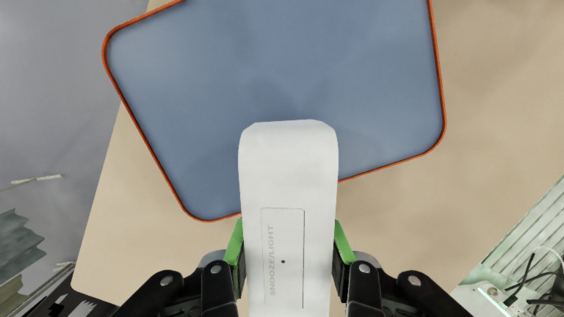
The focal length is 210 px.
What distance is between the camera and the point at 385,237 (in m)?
0.325

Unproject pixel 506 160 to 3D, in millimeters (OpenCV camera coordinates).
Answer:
(314, 3, 289)

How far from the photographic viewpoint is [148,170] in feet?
0.969

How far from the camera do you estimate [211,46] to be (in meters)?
0.168

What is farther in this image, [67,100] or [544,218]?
[67,100]

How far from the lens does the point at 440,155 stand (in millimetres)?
287

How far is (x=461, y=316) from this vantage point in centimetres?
7.0

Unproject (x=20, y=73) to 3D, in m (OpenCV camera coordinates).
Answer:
(-1.397, -0.457, 1.102)

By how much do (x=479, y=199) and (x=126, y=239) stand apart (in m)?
0.545

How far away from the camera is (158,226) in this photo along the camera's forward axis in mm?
321

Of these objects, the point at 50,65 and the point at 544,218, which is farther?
the point at 50,65

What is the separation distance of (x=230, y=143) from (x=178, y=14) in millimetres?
108

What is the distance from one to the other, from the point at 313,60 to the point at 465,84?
8.86 inches

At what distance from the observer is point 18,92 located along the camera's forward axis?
1130mm

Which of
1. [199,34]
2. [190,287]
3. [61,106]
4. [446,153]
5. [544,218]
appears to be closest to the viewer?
[190,287]

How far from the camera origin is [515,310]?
49.6 centimetres

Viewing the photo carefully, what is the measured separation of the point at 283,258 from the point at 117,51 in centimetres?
20.4
